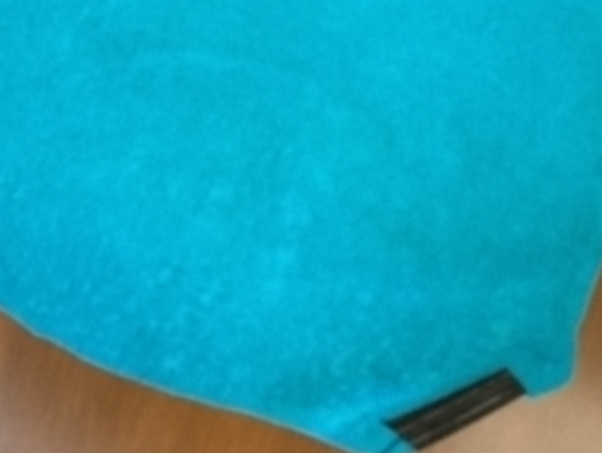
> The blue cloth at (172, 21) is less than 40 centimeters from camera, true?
yes
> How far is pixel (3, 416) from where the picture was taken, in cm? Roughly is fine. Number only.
22
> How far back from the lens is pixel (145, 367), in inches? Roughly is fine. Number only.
9
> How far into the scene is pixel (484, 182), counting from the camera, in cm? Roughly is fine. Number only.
23
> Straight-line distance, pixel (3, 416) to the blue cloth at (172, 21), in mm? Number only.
190
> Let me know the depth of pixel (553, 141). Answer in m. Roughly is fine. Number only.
0.23
